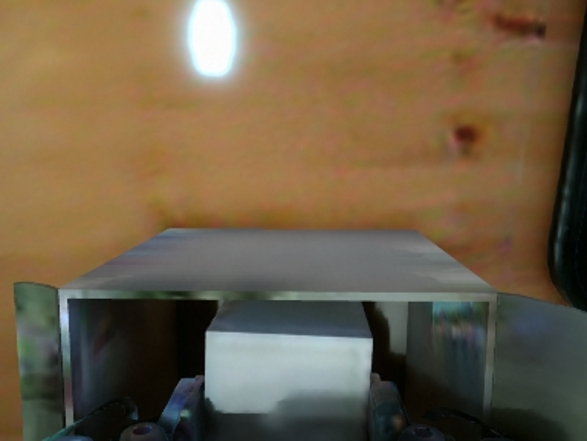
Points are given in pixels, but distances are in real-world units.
How far do you reckon point x=260, y=248 is from point x=332, y=235?

50 millimeters.

Point x=317, y=357 from point x=129, y=300, distance?

78 millimeters.

How far does point x=129, y=300 lie from the point of view of this shot?

208 millimeters.

Camera distance of point x=240, y=340?

184 millimeters.

For this image, determine the depth of point x=332, y=235.

257 millimeters.

From the camera's point of view, which is nearer: point x=520, y=401 or point x=317, y=357?

Point x=520, y=401.

